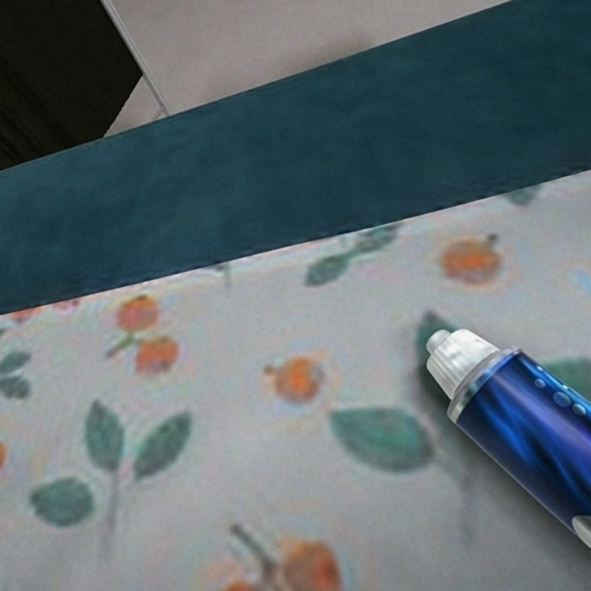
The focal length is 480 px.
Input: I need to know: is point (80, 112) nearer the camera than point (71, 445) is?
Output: No
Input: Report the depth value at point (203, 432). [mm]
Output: 226 millimetres
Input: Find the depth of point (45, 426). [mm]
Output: 250 millimetres
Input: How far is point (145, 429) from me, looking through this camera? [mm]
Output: 234 millimetres
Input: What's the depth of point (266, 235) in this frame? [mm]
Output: 277 millimetres
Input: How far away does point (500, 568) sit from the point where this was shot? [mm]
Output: 171 millimetres
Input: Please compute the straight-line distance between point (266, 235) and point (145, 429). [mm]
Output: 121 millimetres
